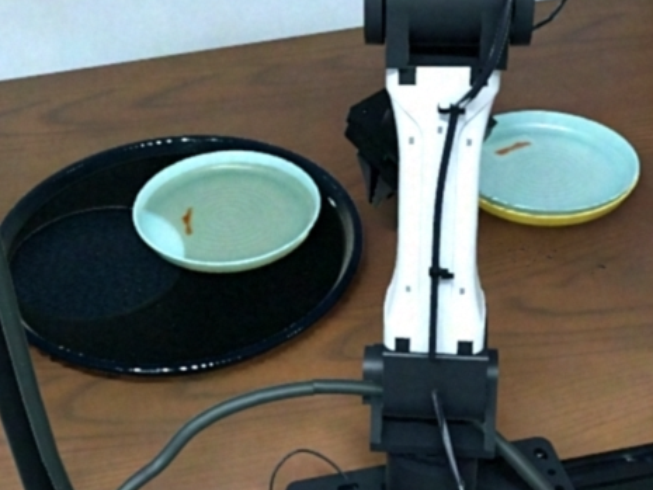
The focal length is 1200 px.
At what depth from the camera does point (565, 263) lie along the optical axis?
1124 millimetres

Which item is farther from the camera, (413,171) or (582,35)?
(582,35)

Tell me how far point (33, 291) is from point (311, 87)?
0.438 metres

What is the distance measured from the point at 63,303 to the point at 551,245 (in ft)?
1.512

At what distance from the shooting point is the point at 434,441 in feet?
2.618

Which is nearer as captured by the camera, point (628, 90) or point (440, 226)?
point (440, 226)

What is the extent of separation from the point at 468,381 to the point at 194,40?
0.803 m

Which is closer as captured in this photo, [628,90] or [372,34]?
[372,34]

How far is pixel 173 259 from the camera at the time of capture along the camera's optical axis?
111.6cm

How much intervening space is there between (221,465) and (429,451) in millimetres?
212

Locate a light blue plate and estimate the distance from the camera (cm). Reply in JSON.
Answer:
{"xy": [166, 247], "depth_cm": 115.0}

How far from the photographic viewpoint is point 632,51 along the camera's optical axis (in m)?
1.421

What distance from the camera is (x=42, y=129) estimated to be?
1.335 metres

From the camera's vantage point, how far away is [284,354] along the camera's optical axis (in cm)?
103.9

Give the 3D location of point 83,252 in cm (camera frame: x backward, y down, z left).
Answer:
(-115.5, 0.7, 23.7)

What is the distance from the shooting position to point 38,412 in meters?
0.661

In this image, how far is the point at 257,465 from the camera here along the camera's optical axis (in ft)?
3.087

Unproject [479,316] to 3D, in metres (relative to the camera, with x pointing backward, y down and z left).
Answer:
(-0.755, 0.045, -0.096)

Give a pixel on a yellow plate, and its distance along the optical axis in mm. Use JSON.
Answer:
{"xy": [568, 218], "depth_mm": 1149}
